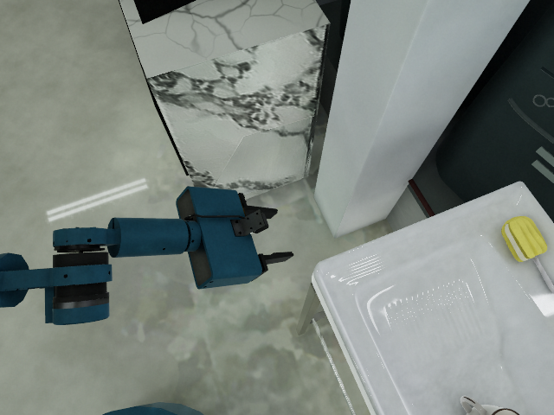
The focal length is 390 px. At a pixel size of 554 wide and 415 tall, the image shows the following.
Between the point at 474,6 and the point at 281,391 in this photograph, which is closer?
the point at 474,6

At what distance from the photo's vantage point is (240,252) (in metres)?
0.54

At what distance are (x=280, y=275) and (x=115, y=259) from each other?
0.67 meters

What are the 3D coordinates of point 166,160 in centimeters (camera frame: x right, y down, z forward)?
(-49.6, -21.2, 173.0)

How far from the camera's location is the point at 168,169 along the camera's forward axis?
1.71 m

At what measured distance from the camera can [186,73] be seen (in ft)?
3.04

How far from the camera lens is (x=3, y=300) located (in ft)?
1.36

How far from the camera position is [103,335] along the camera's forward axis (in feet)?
4.66

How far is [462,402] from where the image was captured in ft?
2.37

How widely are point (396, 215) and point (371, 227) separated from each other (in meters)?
0.12

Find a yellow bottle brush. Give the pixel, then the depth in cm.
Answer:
(518,239), 70.3 cm

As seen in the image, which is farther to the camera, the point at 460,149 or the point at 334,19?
the point at 334,19

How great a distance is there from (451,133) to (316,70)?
1.567ft

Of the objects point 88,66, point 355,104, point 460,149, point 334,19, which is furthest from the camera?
point 88,66

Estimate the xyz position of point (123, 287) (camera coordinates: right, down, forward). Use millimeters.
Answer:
(-597, 311, 1495)

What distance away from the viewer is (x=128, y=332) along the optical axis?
1.43m

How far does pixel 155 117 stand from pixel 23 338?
3.485 ft

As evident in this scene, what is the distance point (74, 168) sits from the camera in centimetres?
171.7
